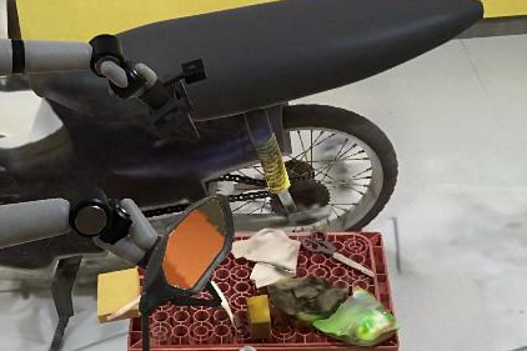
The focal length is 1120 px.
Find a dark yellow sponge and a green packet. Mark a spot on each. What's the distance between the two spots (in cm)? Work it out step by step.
Dark yellow sponge: pixel (260, 315), depth ≈ 190.1 cm
Green packet: pixel (354, 320), depth ≈ 188.7 cm
Difference across the image ≈ 15.8 cm
Depth difference = 190.1 − 188.7 = 1.4 cm
Distance = √(difference across the image² + depth difference²) = √(15.8² + 1.4²) = 15.9 cm
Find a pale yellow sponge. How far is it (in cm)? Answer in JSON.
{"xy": [120, 286], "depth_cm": 201.2}
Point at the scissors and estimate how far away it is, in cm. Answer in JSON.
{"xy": [334, 254], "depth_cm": 207.8}
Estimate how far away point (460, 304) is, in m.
2.854
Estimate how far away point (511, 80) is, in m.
3.706
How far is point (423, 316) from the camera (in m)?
2.822
